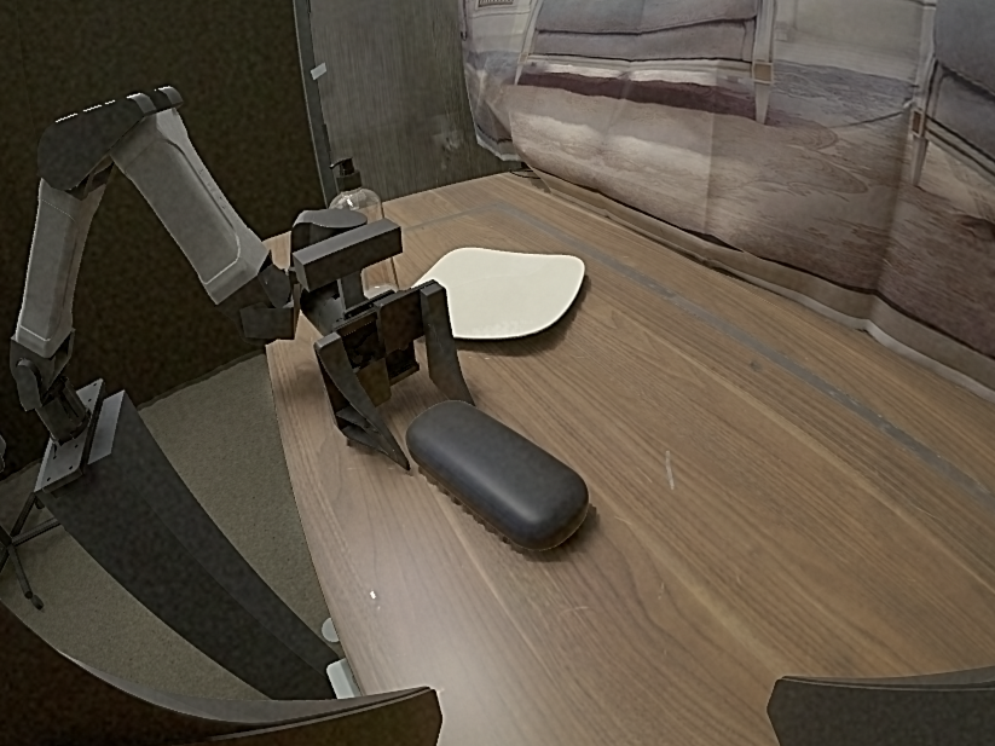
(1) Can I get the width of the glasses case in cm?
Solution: Approximately 6.7 cm.
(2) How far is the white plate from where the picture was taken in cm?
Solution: The camera is 59.6 cm from the white plate.
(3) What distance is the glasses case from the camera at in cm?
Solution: It's about 32.5 cm away.
